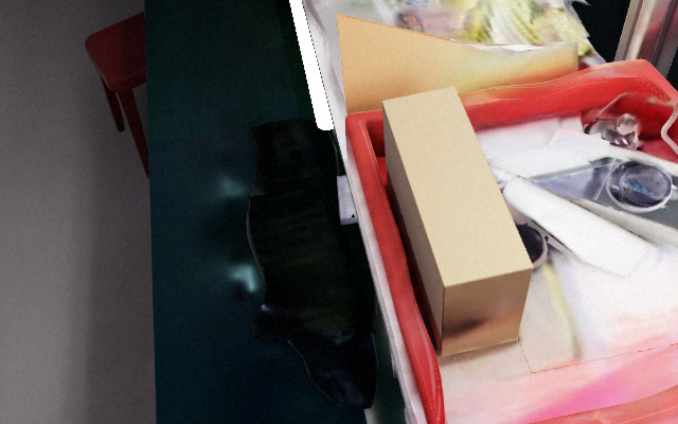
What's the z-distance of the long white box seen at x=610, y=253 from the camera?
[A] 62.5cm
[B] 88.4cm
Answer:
A
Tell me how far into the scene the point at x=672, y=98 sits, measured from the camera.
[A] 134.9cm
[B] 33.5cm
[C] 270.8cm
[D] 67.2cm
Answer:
D
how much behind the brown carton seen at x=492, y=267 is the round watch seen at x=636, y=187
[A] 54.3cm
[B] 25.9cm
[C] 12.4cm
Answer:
C
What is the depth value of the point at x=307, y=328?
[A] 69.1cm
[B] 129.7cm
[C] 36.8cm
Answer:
B
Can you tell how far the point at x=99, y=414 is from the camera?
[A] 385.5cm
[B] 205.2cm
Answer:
B
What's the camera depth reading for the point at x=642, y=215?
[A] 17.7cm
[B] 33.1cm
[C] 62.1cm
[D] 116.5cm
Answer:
C
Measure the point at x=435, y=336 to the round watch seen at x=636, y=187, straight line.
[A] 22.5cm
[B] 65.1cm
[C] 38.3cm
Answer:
A
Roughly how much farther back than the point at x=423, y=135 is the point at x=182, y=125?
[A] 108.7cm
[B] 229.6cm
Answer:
A
